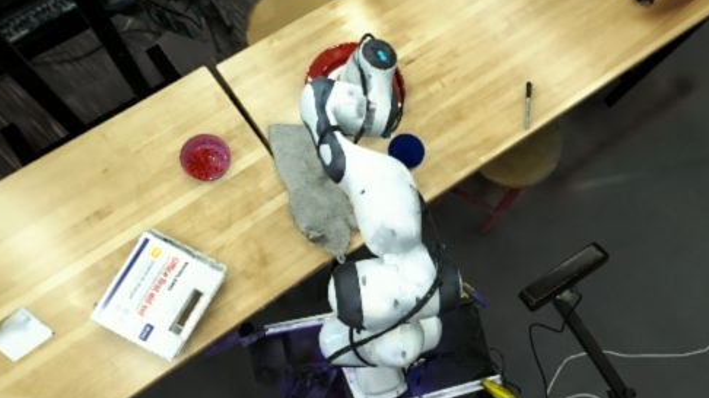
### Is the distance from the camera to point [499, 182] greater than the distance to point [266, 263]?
yes

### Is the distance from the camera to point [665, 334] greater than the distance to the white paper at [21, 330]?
yes

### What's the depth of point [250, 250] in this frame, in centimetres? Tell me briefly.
The depth of point [250, 250] is 163 centimeters.

